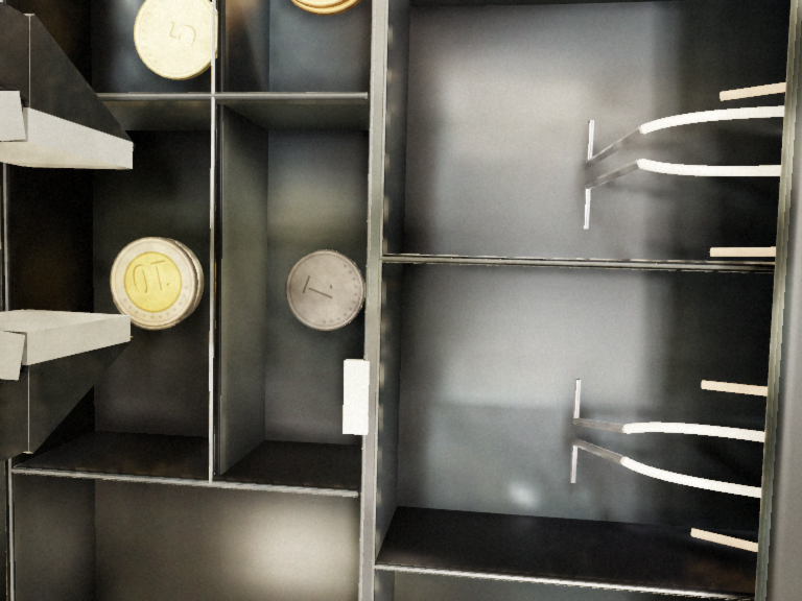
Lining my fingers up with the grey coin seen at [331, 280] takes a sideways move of 0.050 meters to the right.
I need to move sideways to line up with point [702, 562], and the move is 0.150 meters to the right.
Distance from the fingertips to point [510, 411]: 0.124 meters.
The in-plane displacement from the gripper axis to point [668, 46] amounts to 0.144 meters to the right and 0.054 meters up.
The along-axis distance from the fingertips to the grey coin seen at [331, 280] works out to 0.047 meters.
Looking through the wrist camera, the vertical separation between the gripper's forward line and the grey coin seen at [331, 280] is 0.011 meters down.
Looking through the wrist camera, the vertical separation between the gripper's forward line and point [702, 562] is 0.081 meters down.
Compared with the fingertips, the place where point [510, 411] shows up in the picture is lower.
